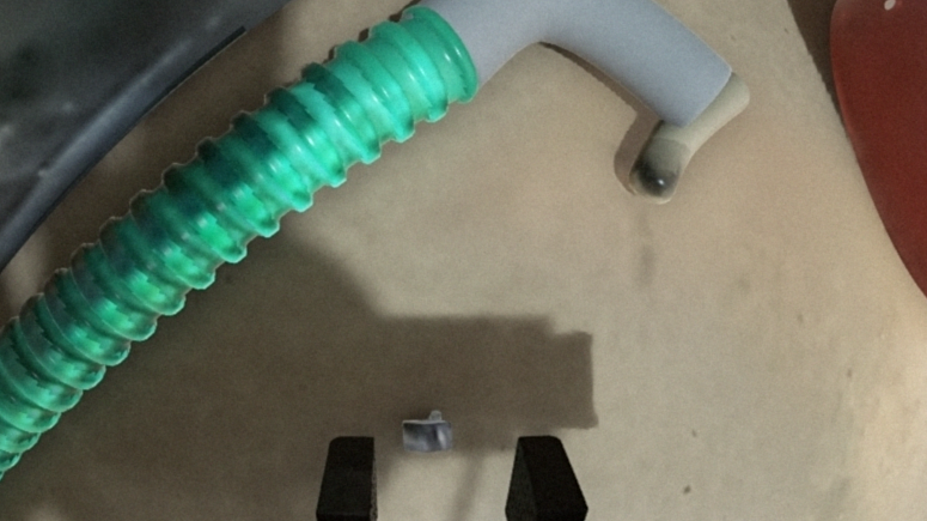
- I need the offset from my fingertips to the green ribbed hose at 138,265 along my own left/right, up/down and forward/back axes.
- left 5.7 cm; up 3.1 cm; forward 2.3 cm
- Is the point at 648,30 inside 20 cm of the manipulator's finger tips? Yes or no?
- yes
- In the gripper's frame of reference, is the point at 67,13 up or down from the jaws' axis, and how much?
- up 8.1 cm
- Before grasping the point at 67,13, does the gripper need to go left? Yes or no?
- yes
